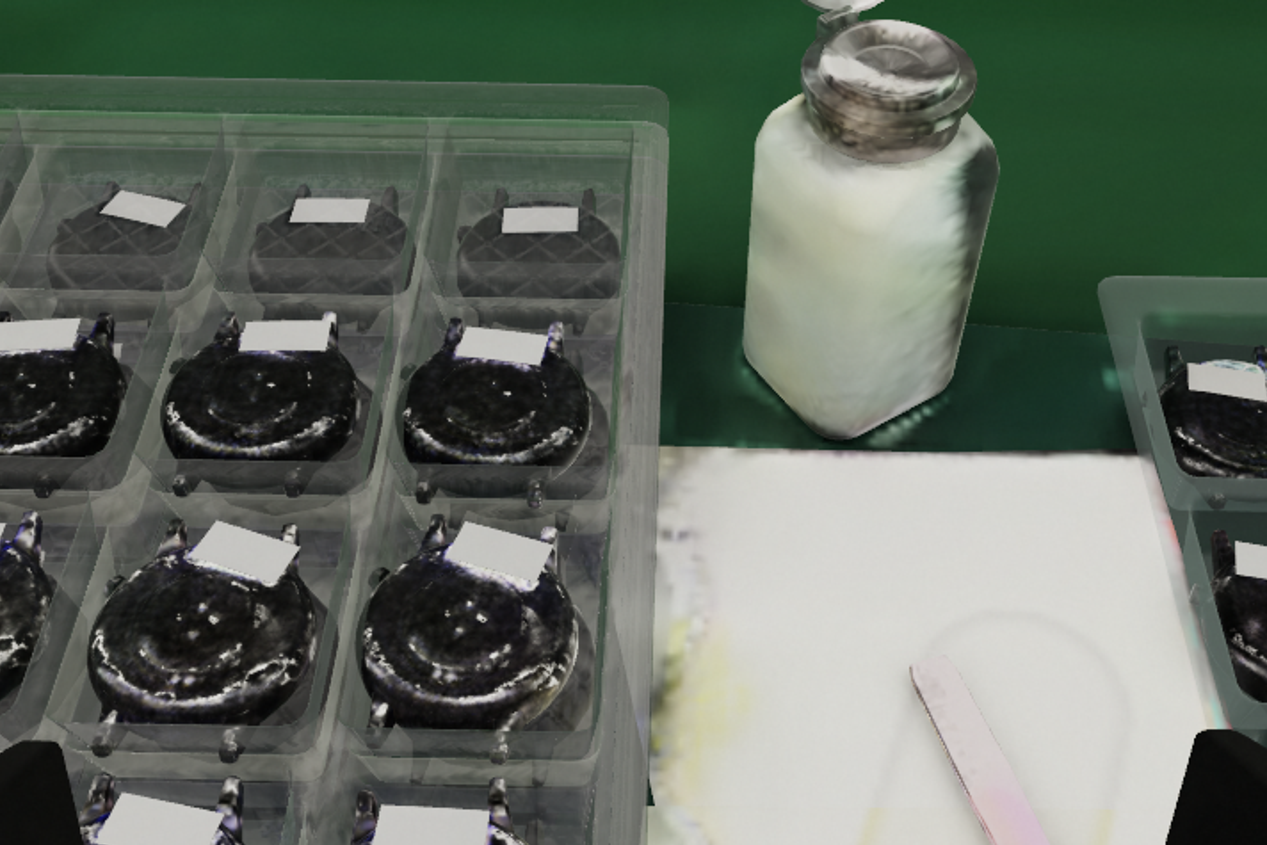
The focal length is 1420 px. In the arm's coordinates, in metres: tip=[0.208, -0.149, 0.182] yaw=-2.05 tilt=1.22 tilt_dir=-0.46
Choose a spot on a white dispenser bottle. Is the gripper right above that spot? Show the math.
White dispenser bottle: at (853, 235)
Where the gripper would land: below the picture
Error right in the picture ≈ 0.047 m
Error up in the picture ≈ 0.191 m
Picture right, in the arm's axes = (cos(yaw), sin(yaw)) = (cos(-2.05), sin(-2.05)) = (-0.461, -0.887)
Picture up, in the arm's axes = (-sin(yaw), cos(yaw)) = (0.887, -0.461)
Move = error right × picture right + error up × picture up = 0.047 × (-0.461, -0.887) + 0.191 × (0.887, -0.461) = (0.148, -0.130) m
Goal = tip + move = (0.208, -0.149) + (0.148, -0.130) = (0.356, -0.279) m
Distance to move = √(0.148² + (-0.130)²) = 0.197 m
Lined up (within 0.02 m)? 0.197 ≥ 0.02, so no
